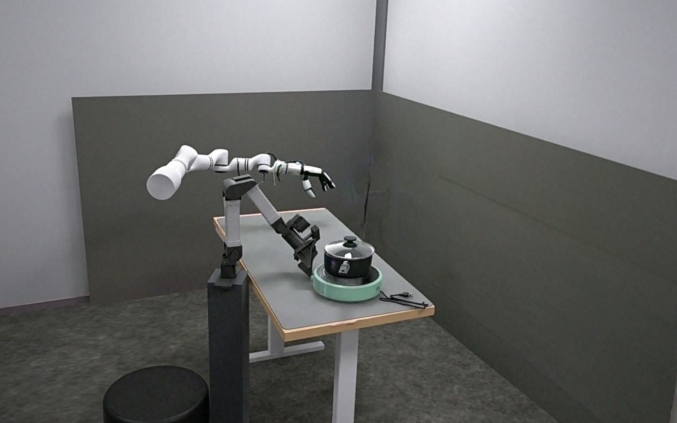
Q1. Let me know the depth of point (72, 200).
A1. 3.81 m

Q2. Tell me if the clear glass pot lid at (351, 248) is nearer to the camera than 1.3 m. (yes/no)
A2. No

Q3. Give an estimate of the distance between the clear glass pot lid at (351, 248) and the green electric stove at (327, 287).
A3. 0.18 m

Q4. Kindly provide the distance between point (65, 183) and point (298, 257).
A4. 1.89 m

Q5. What's the depth to the green electric stove at (327, 287)?
A5. 2.46 m

Q6. Which of the two, point (607, 41) or point (500, 249), is further from the camera?
A6. Point (500, 249)

